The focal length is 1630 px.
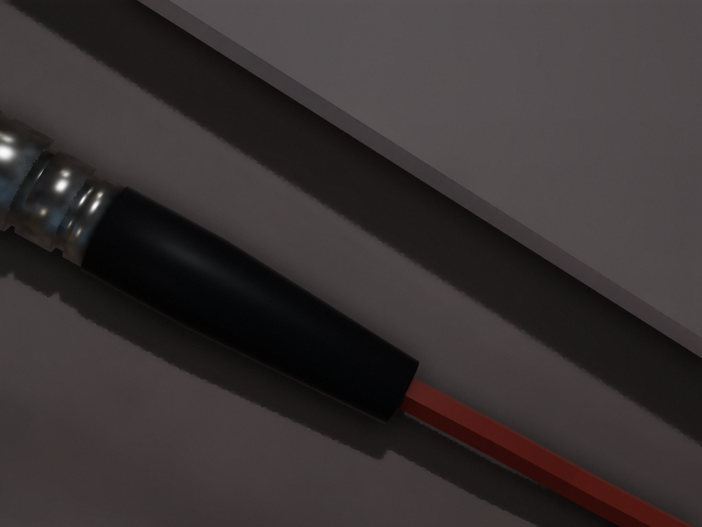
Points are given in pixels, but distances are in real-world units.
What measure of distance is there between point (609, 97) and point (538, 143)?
0.77 inches

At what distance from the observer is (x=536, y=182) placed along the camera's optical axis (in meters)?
0.353

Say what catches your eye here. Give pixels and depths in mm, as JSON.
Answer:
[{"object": "black connector", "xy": [142, 236], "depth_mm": 345}, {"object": "red hose", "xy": [620, 499], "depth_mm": 355}]

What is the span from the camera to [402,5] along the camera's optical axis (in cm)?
35.7

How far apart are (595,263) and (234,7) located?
0.096m

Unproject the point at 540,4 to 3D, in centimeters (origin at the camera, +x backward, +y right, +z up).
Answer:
(-36.1, 4.2, 5.7)

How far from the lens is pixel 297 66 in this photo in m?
0.351

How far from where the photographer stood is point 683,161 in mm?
358

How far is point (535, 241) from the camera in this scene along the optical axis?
1.167 ft

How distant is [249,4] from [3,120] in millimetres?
58

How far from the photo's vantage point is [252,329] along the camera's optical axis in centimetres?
34.7

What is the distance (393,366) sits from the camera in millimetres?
350

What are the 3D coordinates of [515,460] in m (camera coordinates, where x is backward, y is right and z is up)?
(-0.353, 0.036, -0.043)

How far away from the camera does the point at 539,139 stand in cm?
35.5
